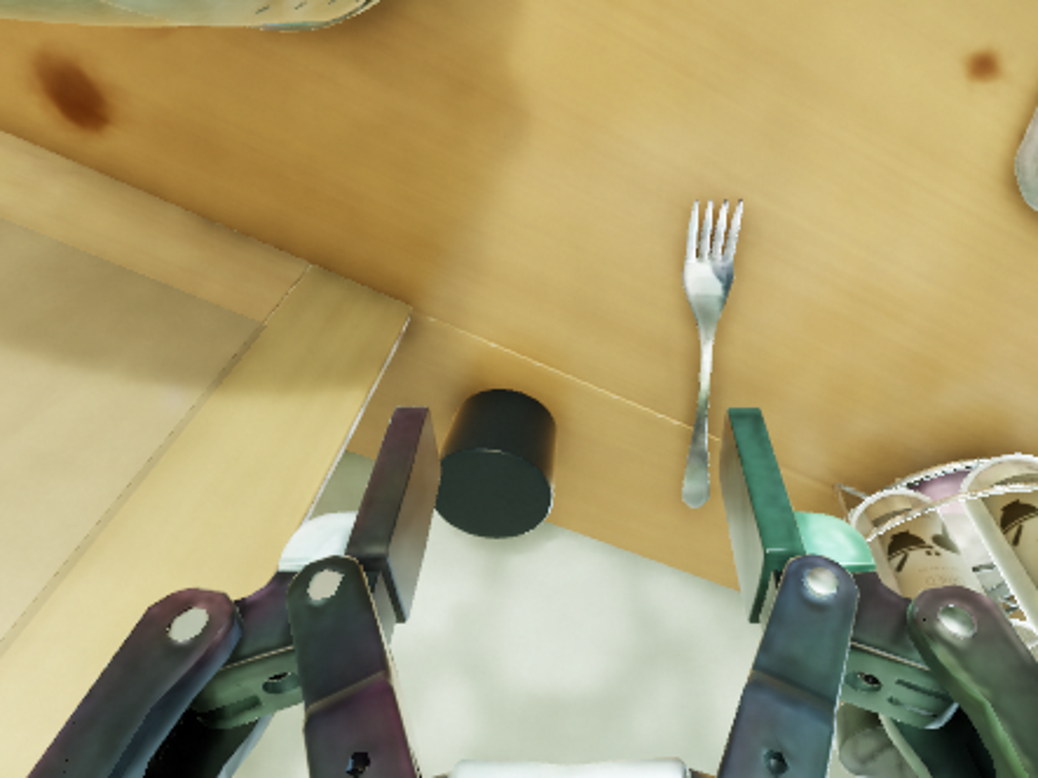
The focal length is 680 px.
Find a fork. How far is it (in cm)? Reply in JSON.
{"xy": [715, 273], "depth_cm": 28.6}
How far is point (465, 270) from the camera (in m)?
0.294
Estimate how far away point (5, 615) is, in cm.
15.8
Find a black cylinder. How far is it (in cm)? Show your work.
Position in the image: (483, 467)
Opposite edges: (490, 538), (503, 389)
Size in pixels = √((503 − 490)² + (538 − 389)²) = 150 px
Physical size ≈ 6.9 cm
Distance from the camera = focal length × physical size / size in pixels = 680 × 6.9 / 150 = 31.3 cm
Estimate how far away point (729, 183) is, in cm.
26.8
